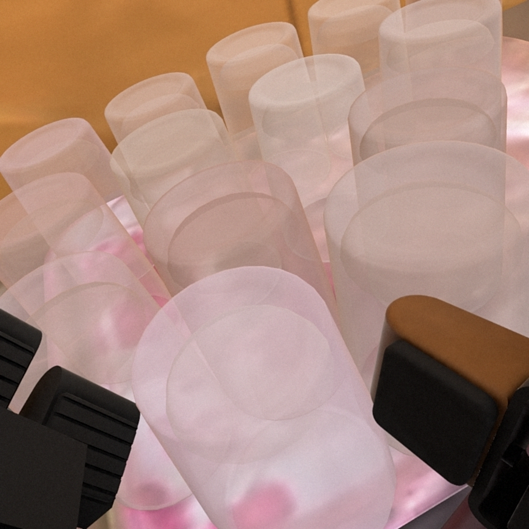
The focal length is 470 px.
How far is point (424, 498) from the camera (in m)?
0.143
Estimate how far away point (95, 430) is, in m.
0.104
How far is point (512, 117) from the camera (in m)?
0.287
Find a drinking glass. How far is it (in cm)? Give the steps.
Position in the image: (217, 379)
Endpoints: (172, 461), (358, 371)
Apparent size = √((358 − 172)² + (461 − 371)²) = 207 px
True size ≈ 4.8 cm
Distance = focal length × true size ÷ apparent size = 470 × 4.8 ÷ 207 = 10.9 cm
